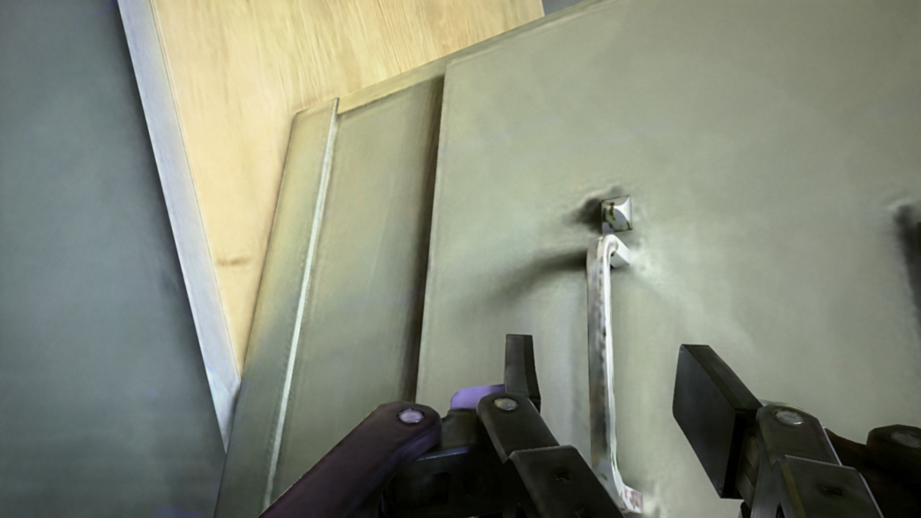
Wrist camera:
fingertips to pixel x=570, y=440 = Left 0.2 cm; down 4.4 cm; forward 3.7 cm
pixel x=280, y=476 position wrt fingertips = Left 13.2 cm; down 10.6 cm; forward 9.8 cm
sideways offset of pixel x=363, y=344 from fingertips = Left 9.3 cm
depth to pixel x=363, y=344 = 29.7 cm
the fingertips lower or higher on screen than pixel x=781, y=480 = Higher
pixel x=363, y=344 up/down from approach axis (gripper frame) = Down 4.5 cm
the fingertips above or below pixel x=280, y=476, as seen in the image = Above
